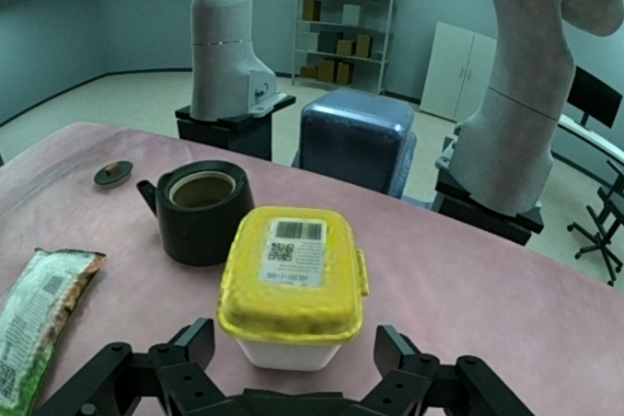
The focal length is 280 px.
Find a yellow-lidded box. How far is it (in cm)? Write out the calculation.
Location: (292, 261)
Edges: (221, 282), (368, 294)
Span in pixels = sqrt((368 - 221)^2 + (294 - 282)^2) = 147 px
Actual span: about 7.7 cm
Depth = focal length * actual span / span in pixels = 280 * 7.7 / 147 = 14.7 cm
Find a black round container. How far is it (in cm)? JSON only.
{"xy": [204, 191], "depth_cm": 28.3}
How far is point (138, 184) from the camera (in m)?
0.234
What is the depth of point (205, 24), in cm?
35.8
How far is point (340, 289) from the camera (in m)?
0.129
